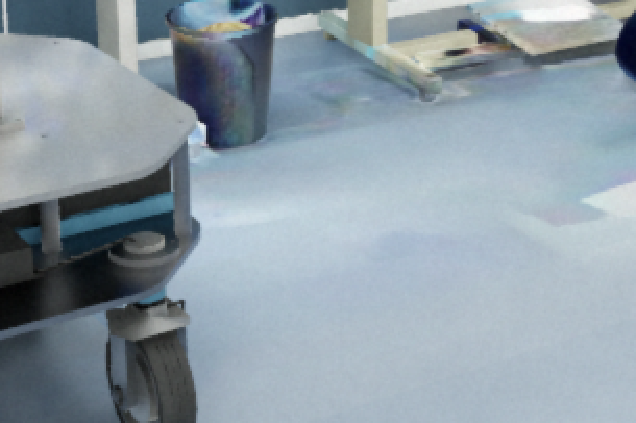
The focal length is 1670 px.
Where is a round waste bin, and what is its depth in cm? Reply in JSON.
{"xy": [207, 78], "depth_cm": 296.2}
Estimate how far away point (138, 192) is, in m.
2.069
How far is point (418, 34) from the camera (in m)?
3.701
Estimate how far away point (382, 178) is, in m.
2.905
